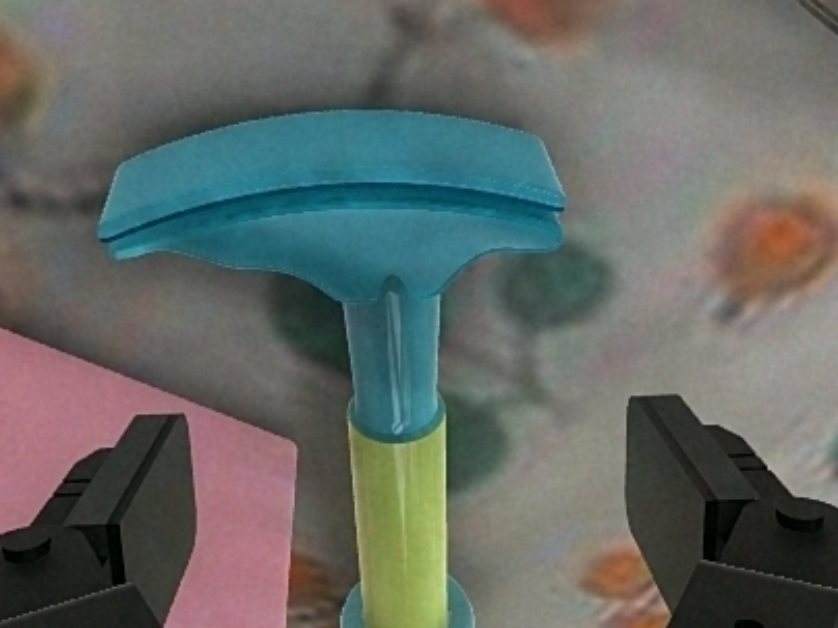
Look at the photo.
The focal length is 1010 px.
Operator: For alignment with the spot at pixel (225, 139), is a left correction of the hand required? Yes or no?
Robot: yes
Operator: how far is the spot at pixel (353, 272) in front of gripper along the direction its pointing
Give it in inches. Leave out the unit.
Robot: 0.8
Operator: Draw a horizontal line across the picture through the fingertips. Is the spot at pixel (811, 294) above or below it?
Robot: above
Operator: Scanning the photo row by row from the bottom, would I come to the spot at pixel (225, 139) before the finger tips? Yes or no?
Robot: no
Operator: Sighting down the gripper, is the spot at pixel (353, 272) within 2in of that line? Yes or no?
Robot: yes
